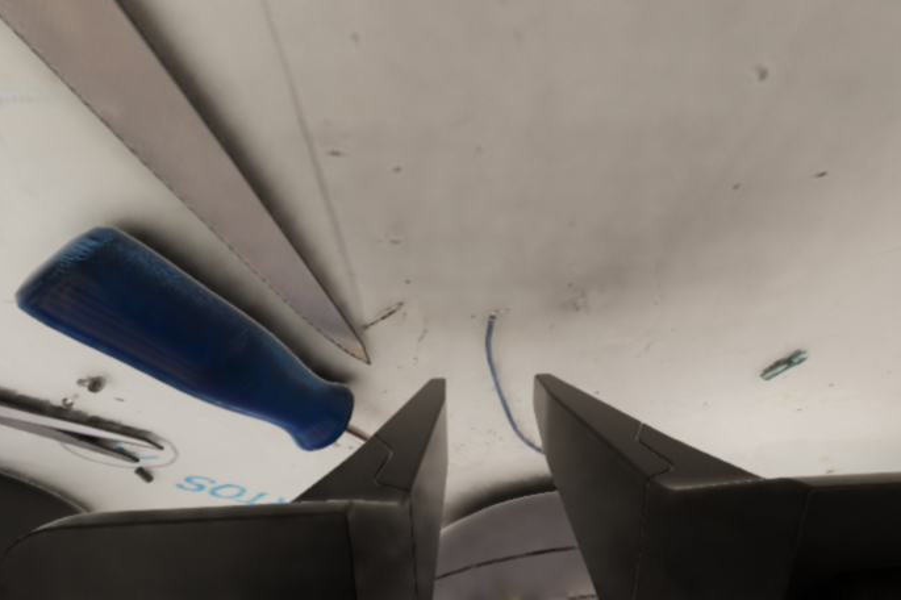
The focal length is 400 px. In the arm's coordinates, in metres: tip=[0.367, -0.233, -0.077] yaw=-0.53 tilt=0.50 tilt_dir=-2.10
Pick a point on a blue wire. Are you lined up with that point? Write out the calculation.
Blue wire: pixel (513, 424)
Spot straight below the gripper: (482, 330)
Offset right in the picture ≈ 0.015 m
Offset up in the picture ≈ -0.056 m
Picture right, in the arm's axes = (cos(yaw), sin(yaw)) = (cos(-0.53), sin(-0.53)) = (0.863, -0.506)
Picture up, in the arm's axes = (-sin(yaw), cos(yaw)) = (0.506, 0.863)
Move = offset right × picture right + offset up × picture up = 0.015 × (0.863, -0.506) + (-0.056) × (0.506, 0.863) = (-0.015, -0.056) m
New position = tip + move = (0.367, -0.233) + (-0.015, -0.056) = (0.352, -0.289) m
Length of the move = √((-0.015)² + (-0.056)²) = 0.058 m
Lined up (within 0.02 m)? 0.058 ≥ 0.02, so no
